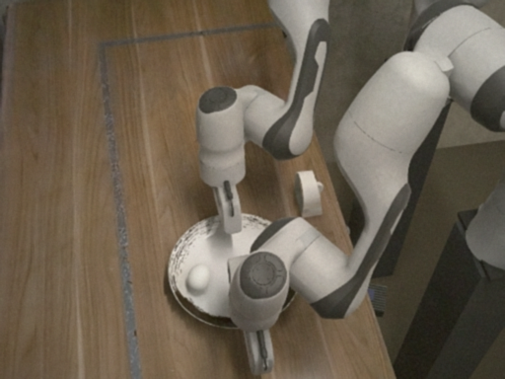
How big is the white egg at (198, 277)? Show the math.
Actual size ≈ 5.3 cm
Edges: (198, 263), (198, 291)
Apparent size = 291 − 263 = 28 px
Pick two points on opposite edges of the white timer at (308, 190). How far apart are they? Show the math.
Actual size ≈ 10.1 cm
Edges: (308, 170), (308, 216)
Apparent size = 216 − 170 = 46 px
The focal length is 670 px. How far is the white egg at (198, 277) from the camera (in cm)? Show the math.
Depth = focal length × actual size ÷ apparent size = 670 × 5.3 ÷ 28 = 126.8 cm
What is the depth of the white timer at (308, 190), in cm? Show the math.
Depth = focal length × actual size ÷ apparent size = 670 × 10.1 ÷ 46 = 147.1 cm
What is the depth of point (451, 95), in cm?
89.7
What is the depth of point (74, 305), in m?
1.301
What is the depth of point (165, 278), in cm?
134.0
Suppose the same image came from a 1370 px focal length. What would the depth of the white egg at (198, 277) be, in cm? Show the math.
Depth = focal length × actual size ÷ apparent size = 1370 × 5.3 ÷ 28 = 259.3 cm
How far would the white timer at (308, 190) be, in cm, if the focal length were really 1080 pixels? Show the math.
Depth = focal length × actual size ÷ apparent size = 1080 × 10.1 ÷ 46 = 237.1 cm
